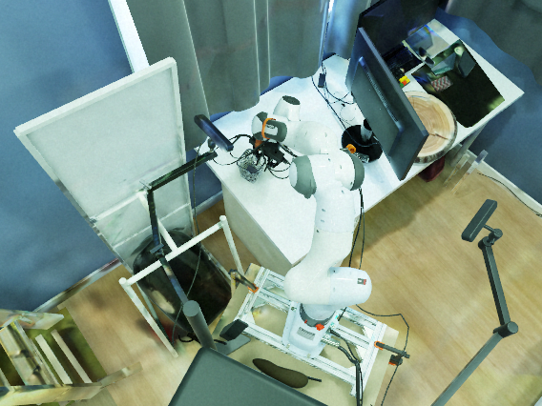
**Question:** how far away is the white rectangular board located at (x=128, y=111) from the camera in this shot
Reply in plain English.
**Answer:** I'd estimate 1.20 meters.

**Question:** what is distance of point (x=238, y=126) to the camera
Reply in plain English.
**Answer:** 2.09 meters, roughly.

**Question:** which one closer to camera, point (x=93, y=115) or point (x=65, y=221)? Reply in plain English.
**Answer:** Closer: point (x=93, y=115)

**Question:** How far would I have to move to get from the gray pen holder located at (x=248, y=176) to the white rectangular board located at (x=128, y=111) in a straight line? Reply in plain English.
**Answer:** About 0.77 meters.

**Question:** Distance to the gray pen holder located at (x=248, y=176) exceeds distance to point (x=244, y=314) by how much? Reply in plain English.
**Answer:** 0.29 meters farther.

